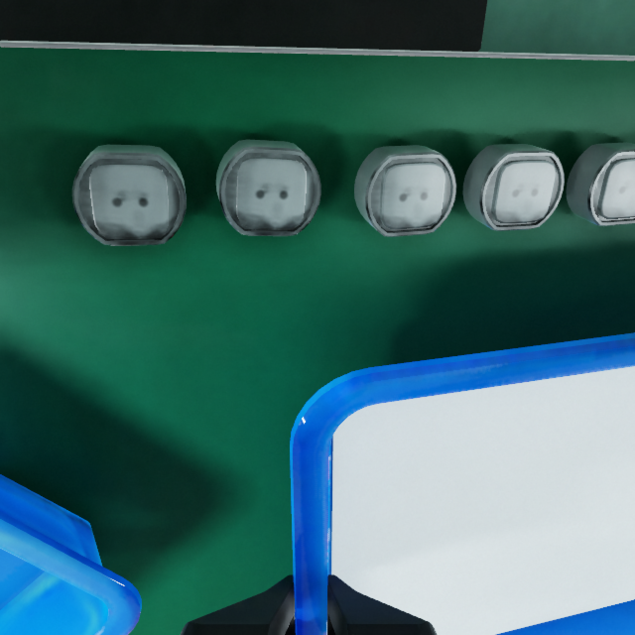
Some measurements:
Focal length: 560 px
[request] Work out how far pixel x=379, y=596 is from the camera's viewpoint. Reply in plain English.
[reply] Somewhere near 8.5 in.
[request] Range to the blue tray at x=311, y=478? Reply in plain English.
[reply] The camera is 6.0 in from the blue tray at x=311, y=478.
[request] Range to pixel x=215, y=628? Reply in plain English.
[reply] 4.7 in.
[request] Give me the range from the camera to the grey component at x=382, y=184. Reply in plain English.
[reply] Depth: 6.2 in.
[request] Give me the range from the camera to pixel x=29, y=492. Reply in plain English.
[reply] About 7.4 in from the camera.
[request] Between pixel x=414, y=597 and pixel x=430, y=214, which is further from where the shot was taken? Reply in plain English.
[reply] My answer is pixel x=414, y=597.
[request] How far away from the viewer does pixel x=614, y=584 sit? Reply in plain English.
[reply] Maybe 10.0 in.
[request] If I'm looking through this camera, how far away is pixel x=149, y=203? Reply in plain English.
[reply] Looks like 5.7 in.
